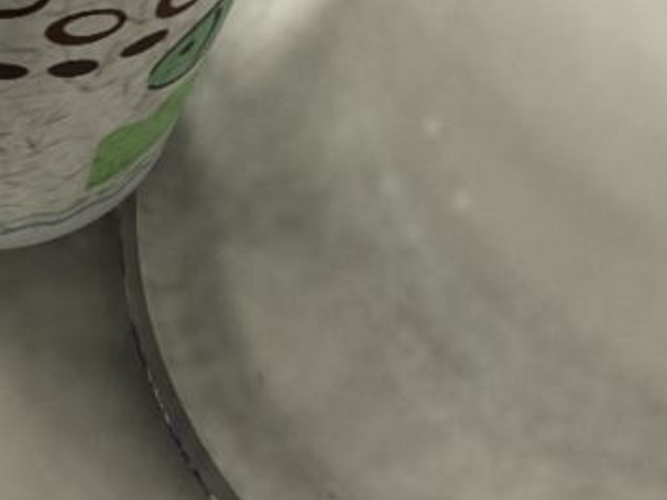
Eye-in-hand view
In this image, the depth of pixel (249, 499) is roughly 19.7 centimeters.
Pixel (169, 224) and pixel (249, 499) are 4.4 centimeters apart.
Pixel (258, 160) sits 20.2 centimeters from the camera.
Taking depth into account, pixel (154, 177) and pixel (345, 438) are 5.1 centimeters apart.
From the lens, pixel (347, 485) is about 19.8 centimeters away.
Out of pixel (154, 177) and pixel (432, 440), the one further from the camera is pixel (154, 177).
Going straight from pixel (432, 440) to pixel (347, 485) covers 1.8 centimeters.
